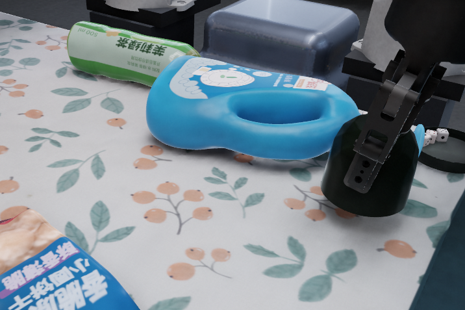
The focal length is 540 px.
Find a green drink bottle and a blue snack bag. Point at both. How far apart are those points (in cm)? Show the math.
Green drink bottle: pixel (93, 47), depth ≈ 70.8 cm
Blue snack bag: pixel (54, 292), depth ≈ 36.7 cm
Offset across the image ≈ 27.7 cm
Depth offset = 70.8 - 36.7 = 34.1 cm
Distance = √(offset across the image² + depth offset²) = √(27.7² + 34.1²) = 43.9 cm
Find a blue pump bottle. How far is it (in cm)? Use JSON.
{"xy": [223, 101], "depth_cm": 55.4}
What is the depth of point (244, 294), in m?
0.42
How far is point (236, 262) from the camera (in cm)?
44.7
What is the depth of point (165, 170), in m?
0.56
